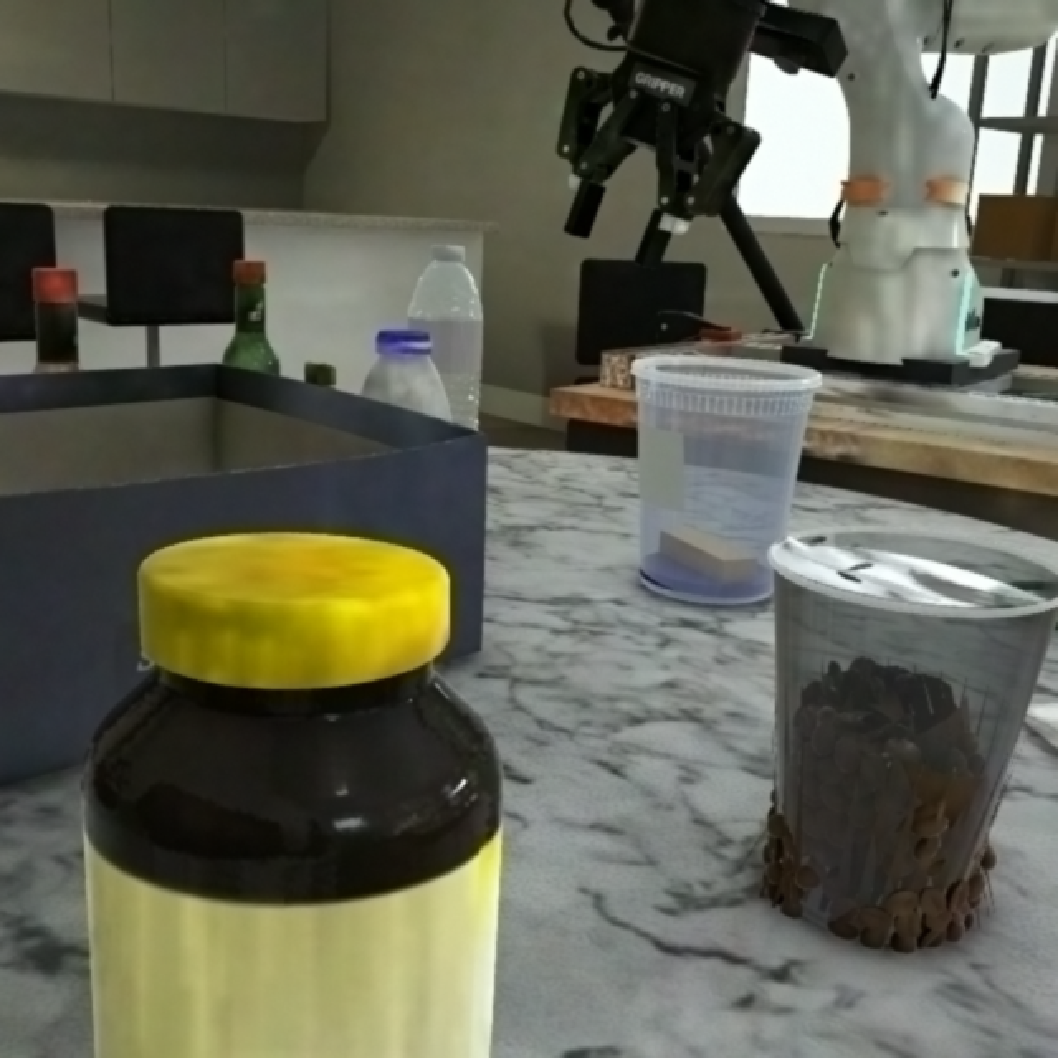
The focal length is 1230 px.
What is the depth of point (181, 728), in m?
0.216
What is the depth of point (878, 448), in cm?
106.8
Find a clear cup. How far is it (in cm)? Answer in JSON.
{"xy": [939, 678], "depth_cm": 36.4}
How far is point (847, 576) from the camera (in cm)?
38.0
